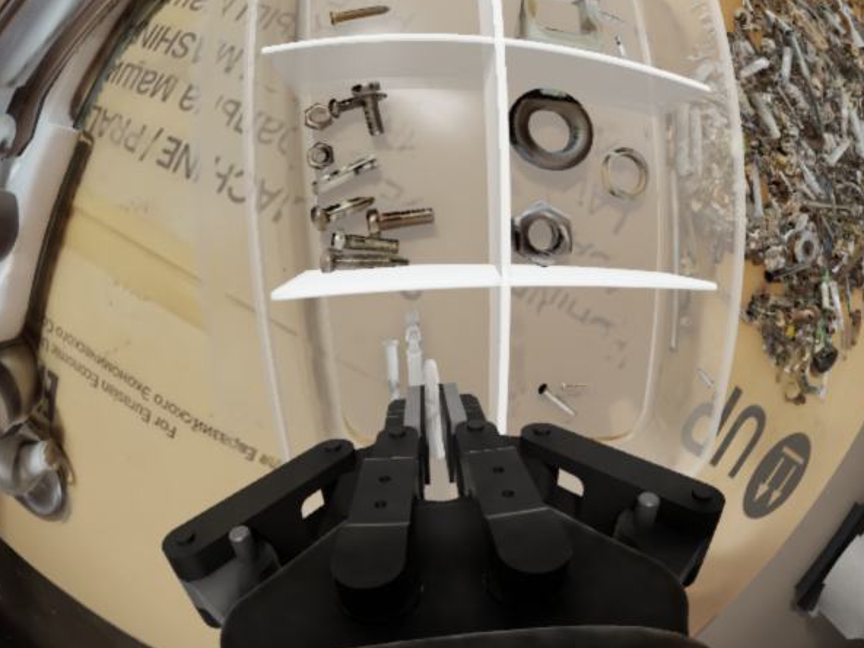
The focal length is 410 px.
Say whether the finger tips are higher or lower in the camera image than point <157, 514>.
higher
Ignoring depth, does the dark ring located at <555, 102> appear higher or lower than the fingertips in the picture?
higher
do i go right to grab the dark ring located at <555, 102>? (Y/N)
Y
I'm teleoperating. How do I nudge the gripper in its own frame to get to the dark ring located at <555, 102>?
5.5 cm to the right / 12.9 cm up / 3.6 cm forward
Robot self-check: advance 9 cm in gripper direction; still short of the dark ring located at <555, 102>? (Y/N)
N
